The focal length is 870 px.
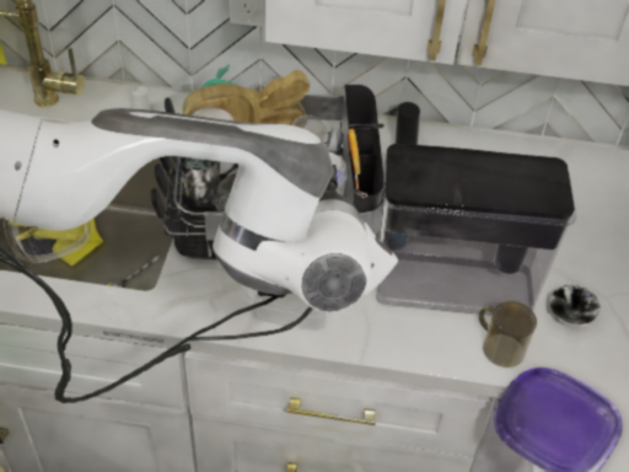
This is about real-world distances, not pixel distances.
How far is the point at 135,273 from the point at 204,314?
40.5cm

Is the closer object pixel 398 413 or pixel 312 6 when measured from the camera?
pixel 312 6

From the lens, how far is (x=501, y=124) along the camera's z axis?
70.89 inches

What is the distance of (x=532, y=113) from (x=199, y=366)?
848 mm

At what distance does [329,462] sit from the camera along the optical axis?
5.443 feet

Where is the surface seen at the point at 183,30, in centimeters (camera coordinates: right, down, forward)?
(-26.4, -41.5, 175.0)

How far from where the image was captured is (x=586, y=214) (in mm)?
1655

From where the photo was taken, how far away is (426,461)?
5.234ft

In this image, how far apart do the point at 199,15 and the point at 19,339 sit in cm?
71.2

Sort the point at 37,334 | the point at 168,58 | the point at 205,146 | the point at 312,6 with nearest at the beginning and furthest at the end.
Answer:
the point at 205,146 < the point at 312,6 < the point at 37,334 < the point at 168,58

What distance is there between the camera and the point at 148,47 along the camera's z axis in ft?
5.883

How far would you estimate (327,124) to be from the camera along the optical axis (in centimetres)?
180.5

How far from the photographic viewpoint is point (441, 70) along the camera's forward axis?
172.8 cm

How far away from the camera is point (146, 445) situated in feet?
5.673

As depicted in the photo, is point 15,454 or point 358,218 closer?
point 358,218

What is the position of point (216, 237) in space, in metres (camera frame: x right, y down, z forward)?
(-0.109, 0.002, 0.973)

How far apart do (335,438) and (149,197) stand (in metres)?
0.678
